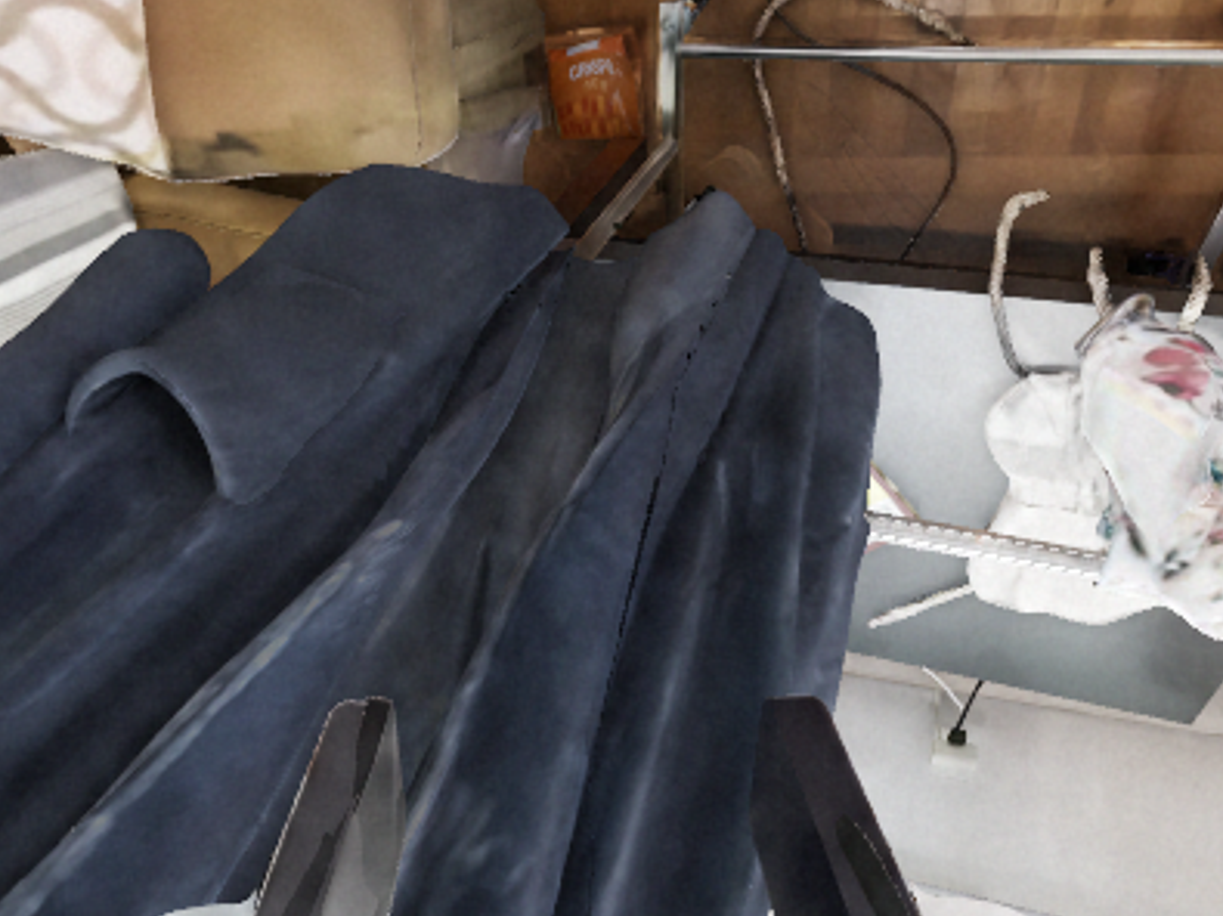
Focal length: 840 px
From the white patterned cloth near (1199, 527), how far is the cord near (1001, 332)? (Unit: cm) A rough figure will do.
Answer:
40 centimeters
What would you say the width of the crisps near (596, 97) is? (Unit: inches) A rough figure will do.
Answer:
5 inches
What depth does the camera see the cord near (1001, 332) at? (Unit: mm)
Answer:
843 millimeters
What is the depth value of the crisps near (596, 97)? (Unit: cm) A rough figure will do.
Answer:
125 centimeters
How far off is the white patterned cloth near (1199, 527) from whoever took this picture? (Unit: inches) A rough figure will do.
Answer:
20 inches
